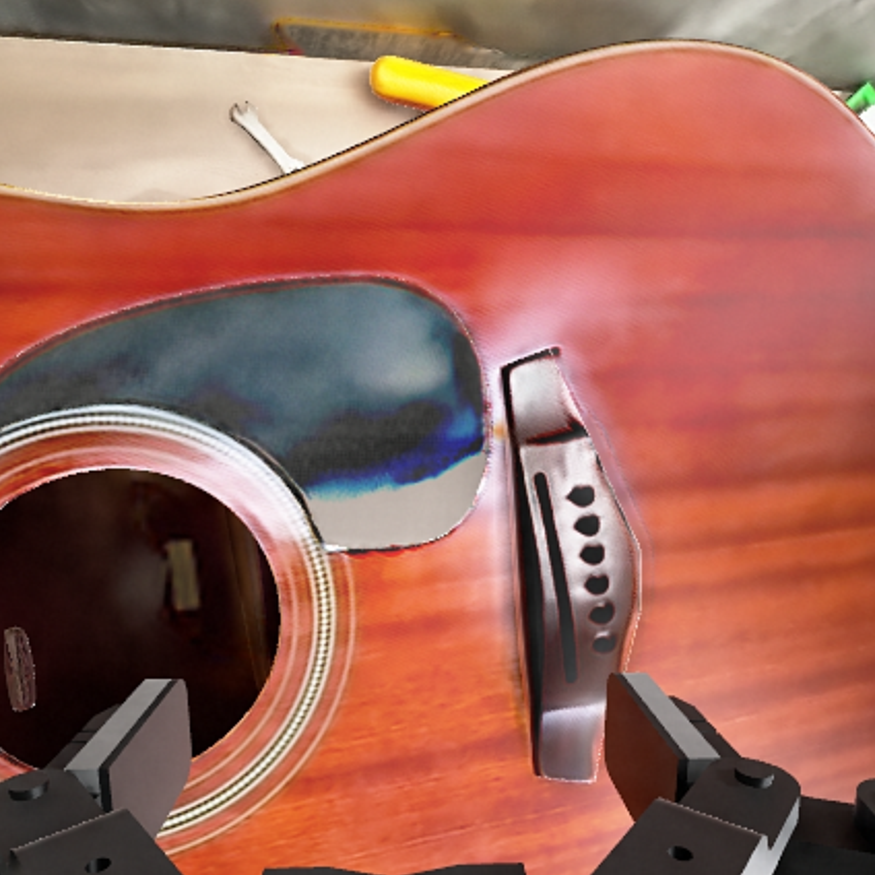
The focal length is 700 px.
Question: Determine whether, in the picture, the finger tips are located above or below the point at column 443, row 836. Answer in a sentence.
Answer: In the picture, the finger tips are above the point at column 443, row 836.

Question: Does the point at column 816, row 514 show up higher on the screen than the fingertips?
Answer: Yes.

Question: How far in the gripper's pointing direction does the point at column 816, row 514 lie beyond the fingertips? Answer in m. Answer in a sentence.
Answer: The forward distance from the fingertips along the gripper's pointing direction to the point at column 816, row 514 is 0.140 meters.

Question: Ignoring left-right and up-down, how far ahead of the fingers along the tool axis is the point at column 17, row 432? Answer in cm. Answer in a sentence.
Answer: In the gripper's forward direction, the gap from the tips to the point at column 17, row 432 measures 8.1 centimeters.

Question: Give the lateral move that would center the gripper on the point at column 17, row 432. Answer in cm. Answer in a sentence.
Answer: The side offset from the fingertips to the point at column 17, row 432 works out to 11.7 centimeters to the left.

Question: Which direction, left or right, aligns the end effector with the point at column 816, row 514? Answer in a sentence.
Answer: To bring the tool in line with the point at column 816, row 514, nudge it right.

